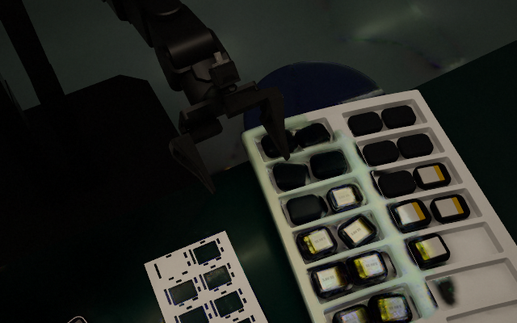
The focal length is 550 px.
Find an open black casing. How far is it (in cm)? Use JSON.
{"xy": [312, 238], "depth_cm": 73.7}
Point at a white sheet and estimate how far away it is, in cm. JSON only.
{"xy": [173, 266], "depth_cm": 73.7}
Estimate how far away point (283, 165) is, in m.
0.81
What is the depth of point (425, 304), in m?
0.68
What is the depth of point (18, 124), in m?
1.13
